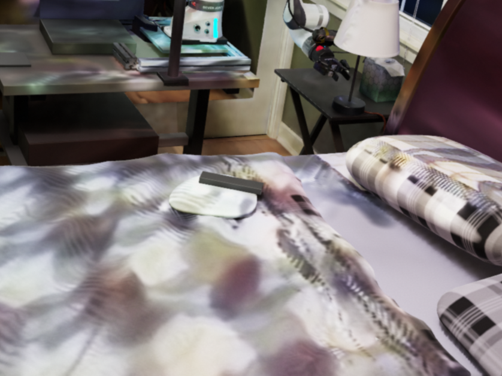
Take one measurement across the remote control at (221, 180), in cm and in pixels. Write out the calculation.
Actual size ≈ 17.4 cm
Endpoints: (199, 176), (262, 188)
Size in the image = √((262 − 199)² + (188 − 176)²) = 64 px
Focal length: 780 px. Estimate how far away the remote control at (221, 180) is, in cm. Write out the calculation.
Distance = focal length × actual size / size in the image = 780 × 17.4 / 64 = 212.1 cm
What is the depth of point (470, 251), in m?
1.891
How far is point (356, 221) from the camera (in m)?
2.131
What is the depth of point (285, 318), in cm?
168.2
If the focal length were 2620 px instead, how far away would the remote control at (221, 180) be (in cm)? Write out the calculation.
Distance = focal length × actual size / size in the image = 2620 × 17.4 / 64 = 712.3 cm
